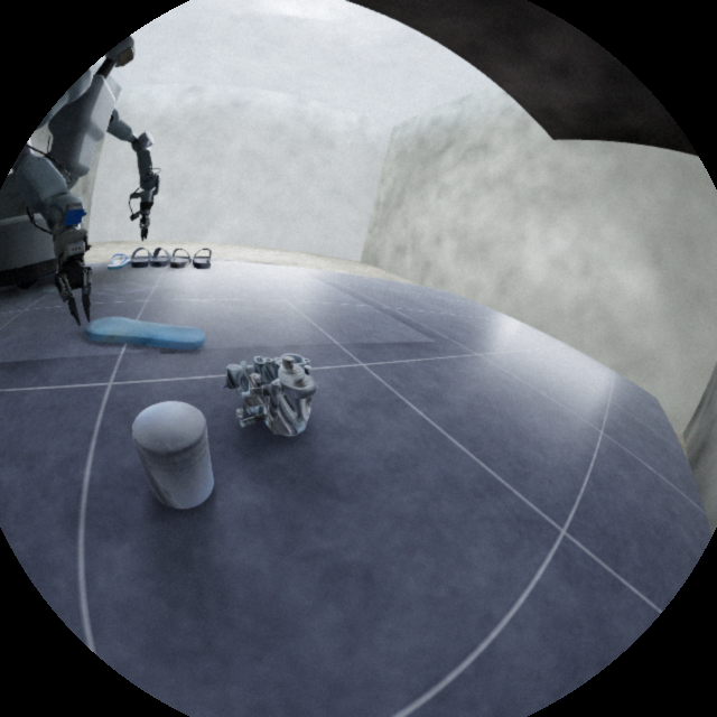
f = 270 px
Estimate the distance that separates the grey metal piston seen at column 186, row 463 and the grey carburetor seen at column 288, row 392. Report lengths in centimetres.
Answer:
11.4cm
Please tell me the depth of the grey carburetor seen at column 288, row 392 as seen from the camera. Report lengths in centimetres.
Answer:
24.2cm
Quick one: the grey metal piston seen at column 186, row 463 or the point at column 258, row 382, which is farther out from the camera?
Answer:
the point at column 258, row 382
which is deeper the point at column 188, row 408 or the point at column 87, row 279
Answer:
the point at column 87, row 279
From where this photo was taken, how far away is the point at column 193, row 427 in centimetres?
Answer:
16.1cm
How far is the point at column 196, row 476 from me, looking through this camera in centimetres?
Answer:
16.0cm
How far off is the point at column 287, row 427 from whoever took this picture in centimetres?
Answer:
25.8cm
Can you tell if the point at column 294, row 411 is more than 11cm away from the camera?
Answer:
yes
